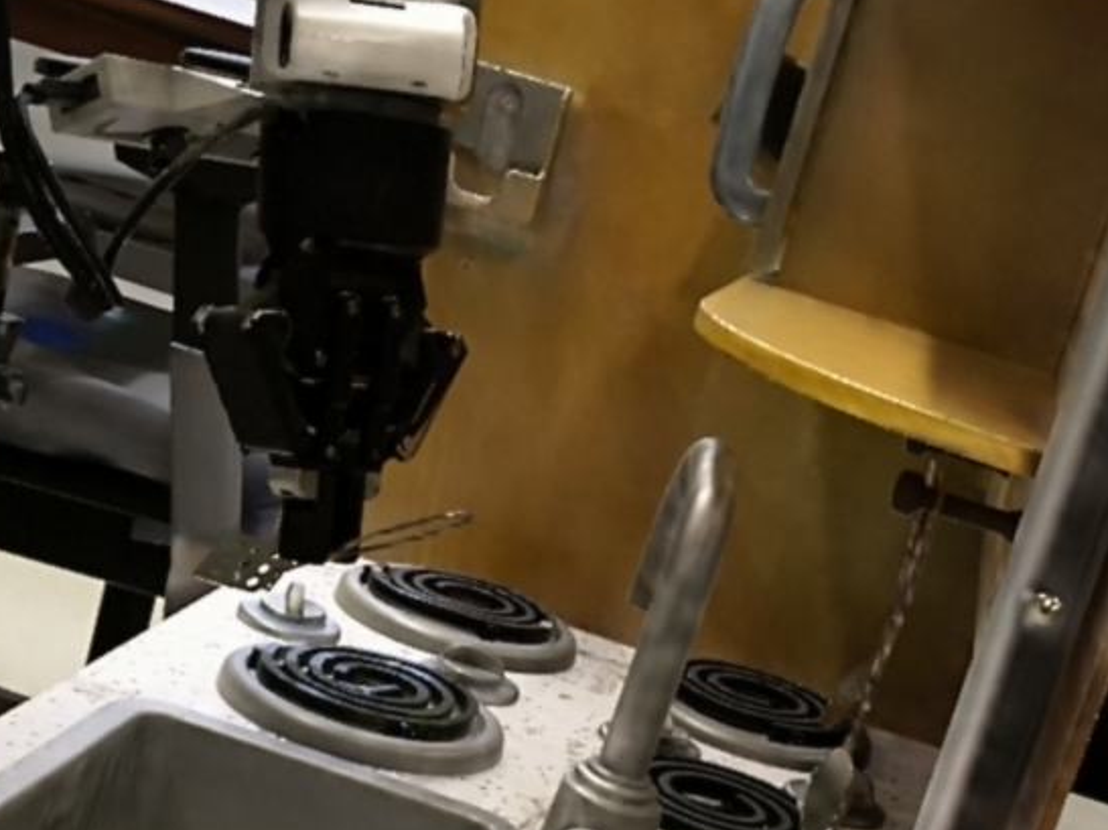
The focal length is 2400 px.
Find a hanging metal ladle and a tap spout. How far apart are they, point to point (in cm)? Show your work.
Hanging metal ladle: at (824, 806), depth ≈ 92.6 cm
Tap spout: at (676, 615), depth ≈ 85.3 cm
Offset in the image plane ≈ 9.4 cm
Depth offset = 92.6 - 85.3 = 7.3 cm
Total distance = √(offset in the image plane² + depth offset²) = √(9.4² + 7.3²) = 11.9 cm
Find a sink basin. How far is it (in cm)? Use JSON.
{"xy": [112, 806], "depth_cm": 100.4}
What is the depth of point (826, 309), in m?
0.962
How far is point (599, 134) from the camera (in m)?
1.301
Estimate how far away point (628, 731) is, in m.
0.865
